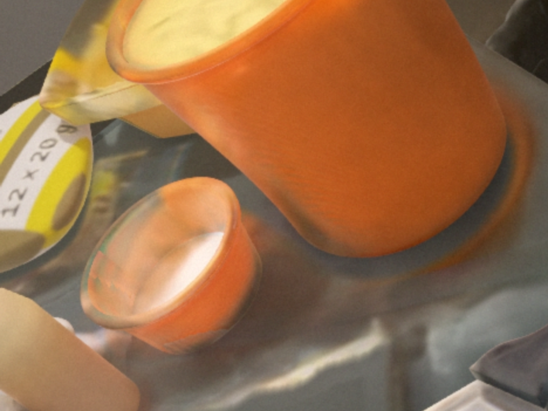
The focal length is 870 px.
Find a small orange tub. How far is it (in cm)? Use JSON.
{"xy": [134, 281], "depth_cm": 64.0}
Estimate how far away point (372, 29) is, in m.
0.49
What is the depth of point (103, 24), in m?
0.81
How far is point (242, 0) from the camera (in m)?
0.49
